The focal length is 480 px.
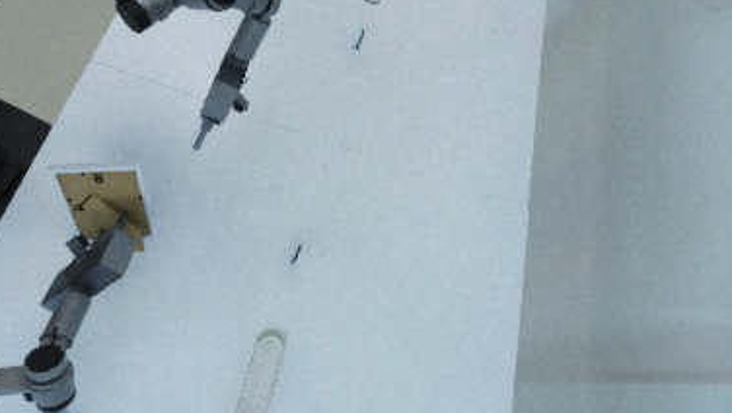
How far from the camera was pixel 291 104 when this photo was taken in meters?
1.273

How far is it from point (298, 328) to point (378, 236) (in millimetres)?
301

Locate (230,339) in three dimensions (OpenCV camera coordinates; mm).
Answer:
(-292, 287, 1042)

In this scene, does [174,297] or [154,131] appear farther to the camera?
[154,131]

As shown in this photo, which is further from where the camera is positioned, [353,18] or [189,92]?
[353,18]

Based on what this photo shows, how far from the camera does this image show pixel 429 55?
57.71 inches

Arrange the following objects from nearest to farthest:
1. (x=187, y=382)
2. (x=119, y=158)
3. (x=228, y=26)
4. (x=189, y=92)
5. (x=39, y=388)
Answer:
(x=39, y=388) → (x=187, y=382) → (x=119, y=158) → (x=189, y=92) → (x=228, y=26)

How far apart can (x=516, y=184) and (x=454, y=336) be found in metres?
0.491

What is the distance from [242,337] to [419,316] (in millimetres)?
424

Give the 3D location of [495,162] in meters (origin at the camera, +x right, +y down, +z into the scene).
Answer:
(0.380, -0.130, 1.406)

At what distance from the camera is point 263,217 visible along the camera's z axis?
115.2 cm

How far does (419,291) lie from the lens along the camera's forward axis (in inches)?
47.51

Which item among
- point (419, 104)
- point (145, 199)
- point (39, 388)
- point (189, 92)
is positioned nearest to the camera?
point (39, 388)

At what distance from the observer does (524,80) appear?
5.076 feet

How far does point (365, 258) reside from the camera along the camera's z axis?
1193 mm

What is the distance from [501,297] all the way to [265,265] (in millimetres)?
616

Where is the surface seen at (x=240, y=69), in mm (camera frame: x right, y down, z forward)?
(-222, -245, 852)

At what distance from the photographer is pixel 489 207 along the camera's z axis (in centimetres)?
134.9

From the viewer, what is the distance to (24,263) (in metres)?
0.975

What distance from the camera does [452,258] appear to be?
126.4cm

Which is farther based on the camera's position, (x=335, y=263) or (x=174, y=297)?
(x=335, y=263)

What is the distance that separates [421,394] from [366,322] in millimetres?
207

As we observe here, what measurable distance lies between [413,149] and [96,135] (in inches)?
31.09
